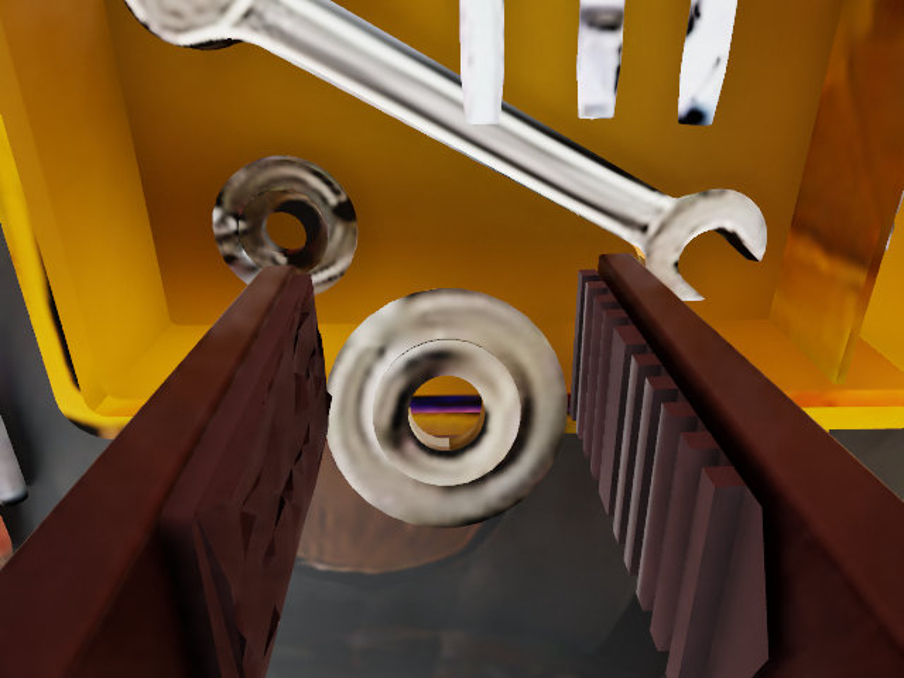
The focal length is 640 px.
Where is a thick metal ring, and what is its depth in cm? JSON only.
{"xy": [503, 449], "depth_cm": 8.2}
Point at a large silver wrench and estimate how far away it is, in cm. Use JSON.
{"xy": [437, 113], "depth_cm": 12.8}
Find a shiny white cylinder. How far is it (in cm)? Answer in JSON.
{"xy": [697, 93], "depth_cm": 12.5}
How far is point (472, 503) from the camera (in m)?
0.09
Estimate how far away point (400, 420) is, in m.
0.08
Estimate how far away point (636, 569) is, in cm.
5.9
